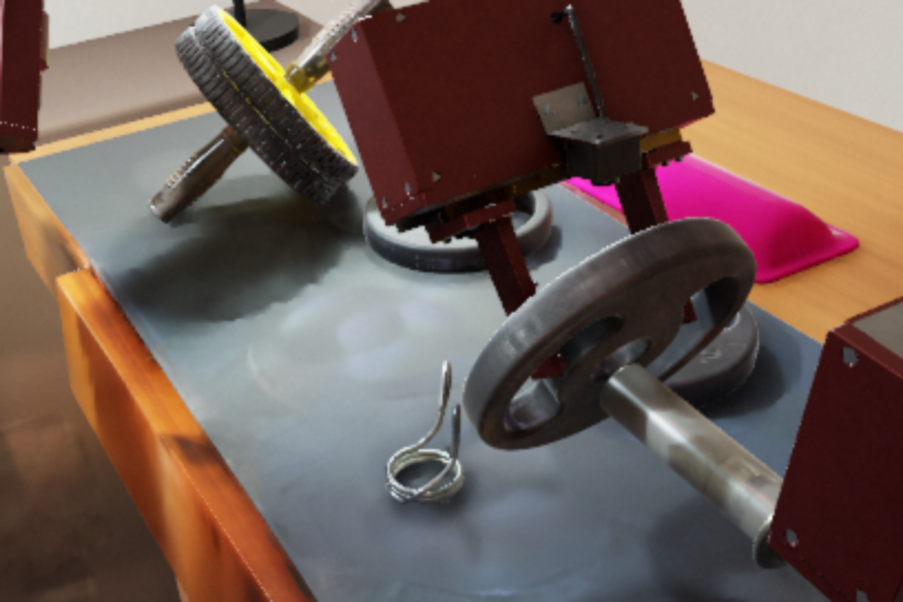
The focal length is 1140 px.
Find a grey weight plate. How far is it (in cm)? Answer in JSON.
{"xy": [636, 302], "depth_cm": 47.9}
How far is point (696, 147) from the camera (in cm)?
97.8
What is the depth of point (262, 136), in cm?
83.4
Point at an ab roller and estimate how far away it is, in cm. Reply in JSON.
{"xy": [302, 162], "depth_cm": 85.4}
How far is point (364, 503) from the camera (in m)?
0.630
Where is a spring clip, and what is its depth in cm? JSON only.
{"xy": [410, 452], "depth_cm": 64.9}
